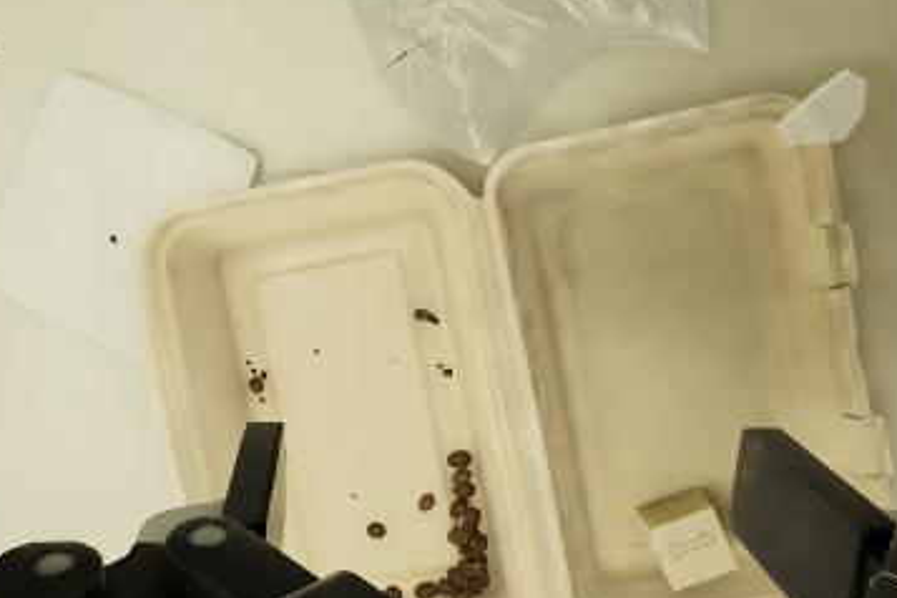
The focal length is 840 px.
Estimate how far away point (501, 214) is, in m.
0.369
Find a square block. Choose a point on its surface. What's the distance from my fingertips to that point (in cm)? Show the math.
Where the fingertips would meet: pixel (498, 445), depth ≈ 17.2 cm
Square block: pixel (687, 538), depth ≈ 36.7 cm
Ahead = object depth - fingertip depth = 36.7 - 17.2 = 19.5 cm
Right of the fingertips ≈ 11.3 cm
Down from the fingertips ≈ 7.7 cm
Straight-line distance = √(ahead² + right² + down²) = √(19.5² + 11.3² + 7.7²) = 23.8 cm
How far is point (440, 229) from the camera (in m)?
0.397
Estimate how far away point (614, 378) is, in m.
0.391
